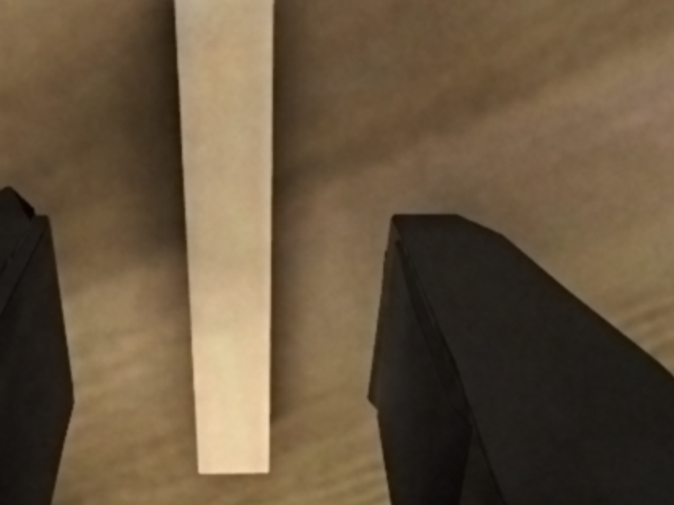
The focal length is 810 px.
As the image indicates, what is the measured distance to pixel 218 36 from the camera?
0.081m

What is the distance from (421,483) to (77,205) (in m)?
0.059

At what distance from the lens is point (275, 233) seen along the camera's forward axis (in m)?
0.106

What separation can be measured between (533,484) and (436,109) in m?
0.059

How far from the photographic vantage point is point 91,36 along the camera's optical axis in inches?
3.54

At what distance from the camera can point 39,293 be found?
0.233ft

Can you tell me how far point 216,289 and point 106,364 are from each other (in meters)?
0.028

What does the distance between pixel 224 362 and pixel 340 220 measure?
0.024 m

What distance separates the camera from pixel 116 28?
0.090m

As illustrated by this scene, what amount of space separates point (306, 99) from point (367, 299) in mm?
31

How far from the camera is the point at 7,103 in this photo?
0.305 ft

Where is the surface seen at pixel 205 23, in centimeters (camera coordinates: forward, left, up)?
(8.0, 1.3, 2.3)

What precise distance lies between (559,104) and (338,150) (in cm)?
2.7

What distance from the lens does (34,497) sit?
0.070 m

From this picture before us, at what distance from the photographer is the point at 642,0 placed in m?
0.095

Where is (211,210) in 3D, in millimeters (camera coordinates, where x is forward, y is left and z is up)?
(92, 15, 5)

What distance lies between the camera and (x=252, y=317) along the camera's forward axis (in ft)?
0.329

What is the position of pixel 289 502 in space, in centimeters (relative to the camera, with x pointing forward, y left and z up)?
(13.3, 0.8, -4.1)
